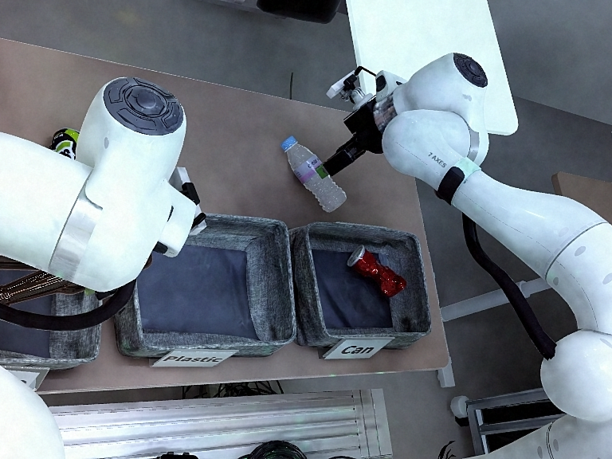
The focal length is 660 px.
Looking at this photo, is the crumpled red can at [396, 282] or the surface at [560, 456] farther from where the picture was taken? crumpled red can at [396, 282]
Looking at this photo, is the surface at [339, 65] or the clear plastic bottle at [303, 164] farther from where the picture was taken? surface at [339, 65]
Looking at this photo, is the surface at [96, 78] or the surface at [252, 22] farther from where the picture was taken? surface at [252, 22]
Looking at this photo, is the surface at [535, 245] or the can sign at [342, 347] farther from where the picture was taken? can sign at [342, 347]
Looking at this photo, is the surface at [168, 83] or the surface at [484, 452] farther from where the picture was taken? surface at [484, 452]
Quick check: how far is the clear plastic bottle at [303, 164] from the crumpled red can at [396, 282]? [meters] Digits only. 0.30
